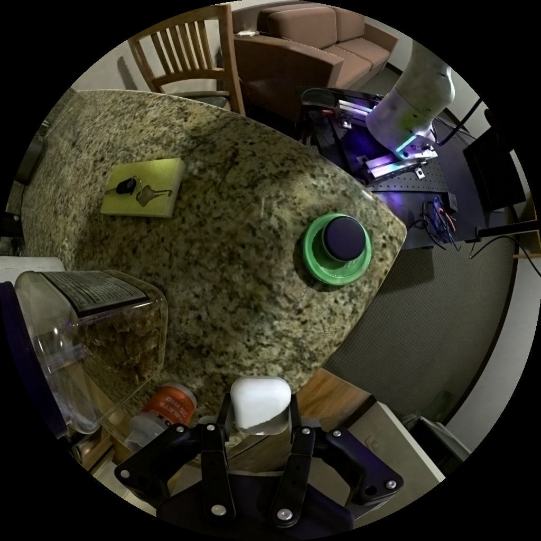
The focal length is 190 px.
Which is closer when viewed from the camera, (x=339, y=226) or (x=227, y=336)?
(x=339, y=226)

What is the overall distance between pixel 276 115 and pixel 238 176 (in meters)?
1.49

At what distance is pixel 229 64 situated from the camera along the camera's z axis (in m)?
0.37

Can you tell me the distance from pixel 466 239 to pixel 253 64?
4.619ft

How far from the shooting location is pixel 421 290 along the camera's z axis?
1141 millimetres

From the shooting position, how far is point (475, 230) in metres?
0.40

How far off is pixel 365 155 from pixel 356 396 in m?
1.58

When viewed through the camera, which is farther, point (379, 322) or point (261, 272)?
point (379, 322)

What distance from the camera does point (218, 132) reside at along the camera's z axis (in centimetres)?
17.9

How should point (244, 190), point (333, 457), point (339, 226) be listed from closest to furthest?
point (333, 457)
point (339, 226)
point (244, 190)

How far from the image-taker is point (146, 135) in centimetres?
18.0

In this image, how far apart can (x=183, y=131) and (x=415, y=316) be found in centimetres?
168.0

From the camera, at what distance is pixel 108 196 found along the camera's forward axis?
163 millimetres

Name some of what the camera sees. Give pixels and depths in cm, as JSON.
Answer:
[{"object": "yellow sponge", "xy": [158, 169], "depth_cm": 16.3}, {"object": "small white container", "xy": [269, 407], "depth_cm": 10.8}, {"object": "wooden chair", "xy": [234, 103], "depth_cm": 58.6}, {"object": "keys", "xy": [130, 186], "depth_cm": 15.6}]

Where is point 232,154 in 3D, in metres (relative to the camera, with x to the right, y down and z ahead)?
(-0.042, -0.130, 0.180)

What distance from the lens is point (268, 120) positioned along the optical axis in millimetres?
1138

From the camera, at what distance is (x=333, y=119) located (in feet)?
1.28

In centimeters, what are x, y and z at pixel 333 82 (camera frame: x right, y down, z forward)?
(34.7, -103.2, 61.4)
